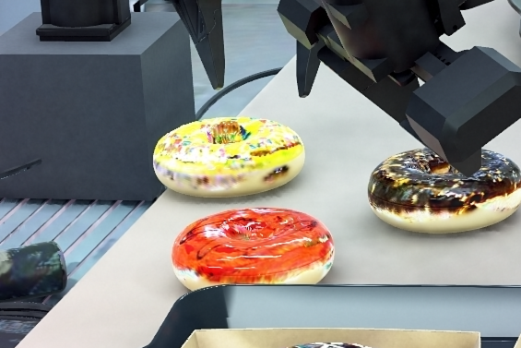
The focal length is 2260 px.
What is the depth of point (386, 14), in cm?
122.5
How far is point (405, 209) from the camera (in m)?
1.338
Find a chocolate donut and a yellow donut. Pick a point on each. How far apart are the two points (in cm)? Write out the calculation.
Chocolate donut: pixel (400, 197), depth ≈ 134.0 cm
Yellow donut: pixel (188, 162), depth ≈ 142.5 cm
Gap across the image ≈ 13.2 cm
Depth gap = 142.5 − 134.0 = 8.5 cm
Straight-line distance = √(gap across the image² + depth gap²) = √(13.2² + 8.5²) = 15.7 cm
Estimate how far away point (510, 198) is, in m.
1.348
